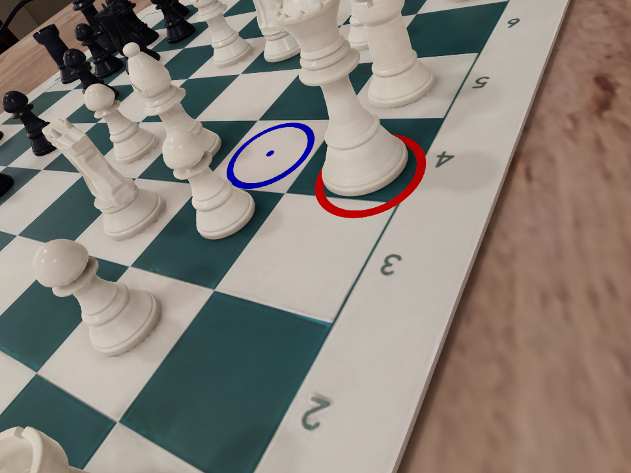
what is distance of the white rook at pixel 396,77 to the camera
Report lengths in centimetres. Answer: 15.4 centimetres
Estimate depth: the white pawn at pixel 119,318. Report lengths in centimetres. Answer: 12.0 centimetres
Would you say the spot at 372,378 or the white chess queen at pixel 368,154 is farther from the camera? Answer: the white chess queen at pixel 368,154
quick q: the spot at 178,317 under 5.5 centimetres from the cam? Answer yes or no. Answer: no
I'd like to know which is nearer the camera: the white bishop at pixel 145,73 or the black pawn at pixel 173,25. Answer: the white bishop
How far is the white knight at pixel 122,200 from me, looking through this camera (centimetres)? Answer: 15.5 centimetres
